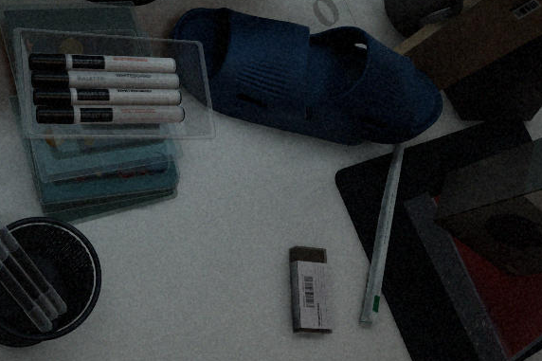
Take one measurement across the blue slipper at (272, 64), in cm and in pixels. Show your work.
Real size ~ 11.7 cm
Opposite edges: (258, 124), (283, 20)
Size in pixels = sqrt((283 - 258)**2 + (124 - 20)**2) = 107 px
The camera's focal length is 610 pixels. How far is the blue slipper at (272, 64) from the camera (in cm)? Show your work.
Distance from the camera = focal length * real size / size in pixels = 610 * 11.7 / 107 = 66.7 cm
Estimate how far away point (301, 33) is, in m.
0.666
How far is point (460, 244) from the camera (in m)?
0.752
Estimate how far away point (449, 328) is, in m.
0.705
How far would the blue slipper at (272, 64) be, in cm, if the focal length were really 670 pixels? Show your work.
Distance from the camera = focal length * real size / size in pixels = 670 * 11.7 / 107 = 73.3 cm
